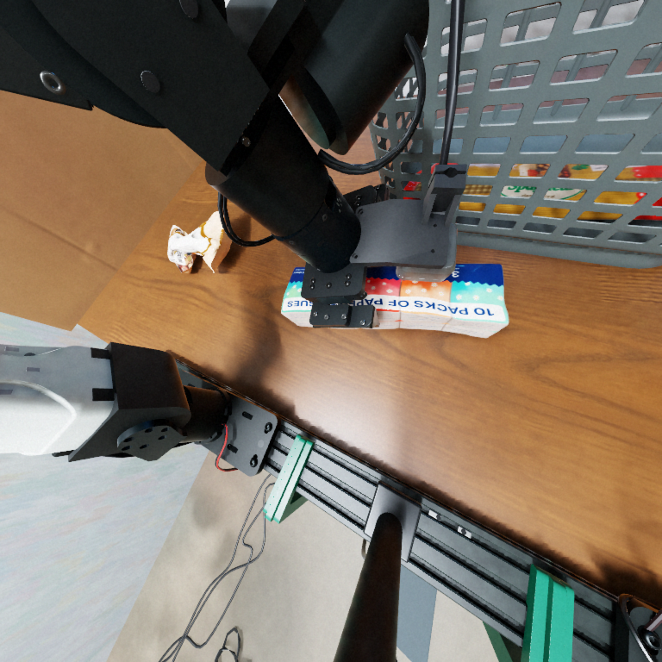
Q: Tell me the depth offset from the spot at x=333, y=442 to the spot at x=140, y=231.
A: Approx. 34.1 cm.
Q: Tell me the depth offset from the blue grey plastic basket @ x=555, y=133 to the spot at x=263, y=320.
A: Approx. 21.1 cm.
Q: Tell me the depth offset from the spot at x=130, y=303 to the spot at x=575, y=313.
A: Approx. -26.4 cm.
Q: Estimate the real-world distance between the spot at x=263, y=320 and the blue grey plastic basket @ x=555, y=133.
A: Approx. 38.3 cm.
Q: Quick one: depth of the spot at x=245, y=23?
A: Approx. 8.5 cm.
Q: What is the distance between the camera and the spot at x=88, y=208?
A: Approx. 51.5 cm.
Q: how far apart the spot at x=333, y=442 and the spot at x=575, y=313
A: Approx. 32.2 cm.
